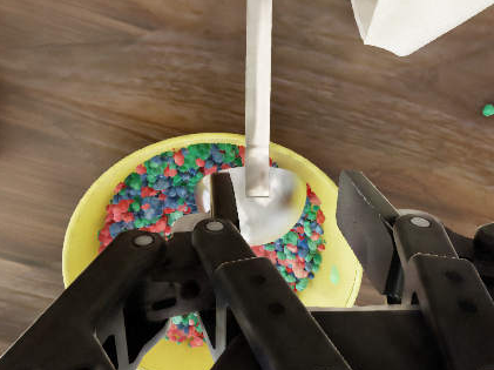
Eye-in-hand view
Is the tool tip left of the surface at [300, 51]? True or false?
true
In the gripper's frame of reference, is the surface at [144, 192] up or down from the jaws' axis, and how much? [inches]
Go 2.0 in down.
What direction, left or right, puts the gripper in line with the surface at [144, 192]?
My answer: left.
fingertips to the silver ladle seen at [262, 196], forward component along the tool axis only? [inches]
Approximately 2.4 in.
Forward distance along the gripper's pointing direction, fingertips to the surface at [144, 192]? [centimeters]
Close to 10.4 cm.
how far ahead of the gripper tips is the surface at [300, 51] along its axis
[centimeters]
Approx. 14.4 cm.
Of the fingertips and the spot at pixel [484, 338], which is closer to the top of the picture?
The fingertips are closer to the top edge than the spot at pixel [484, 338].
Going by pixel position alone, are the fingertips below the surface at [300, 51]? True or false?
True.
